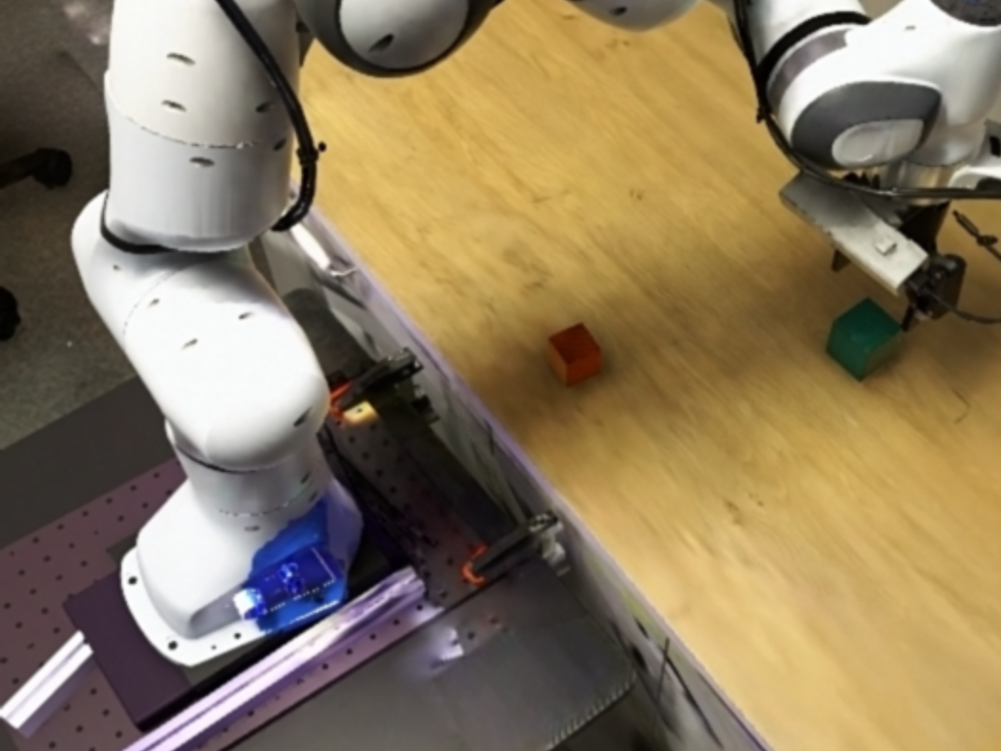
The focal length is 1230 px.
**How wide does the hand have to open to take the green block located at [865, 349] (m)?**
0.070

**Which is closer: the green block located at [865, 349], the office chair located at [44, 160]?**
green block

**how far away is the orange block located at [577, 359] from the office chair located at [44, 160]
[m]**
1.753

